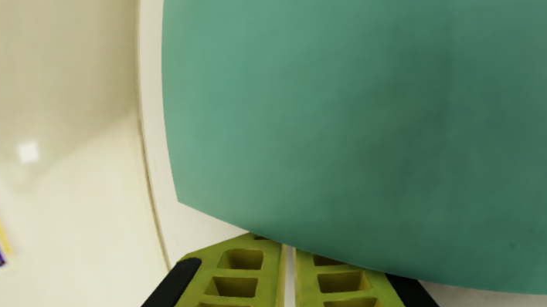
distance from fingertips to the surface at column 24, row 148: 166mm
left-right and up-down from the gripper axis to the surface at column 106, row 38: left: 121mm, up: 68mm
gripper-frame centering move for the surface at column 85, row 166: left: 139mm, down: 12mm
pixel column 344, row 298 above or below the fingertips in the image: below
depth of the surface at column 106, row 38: 144mm
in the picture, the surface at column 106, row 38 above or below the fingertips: above
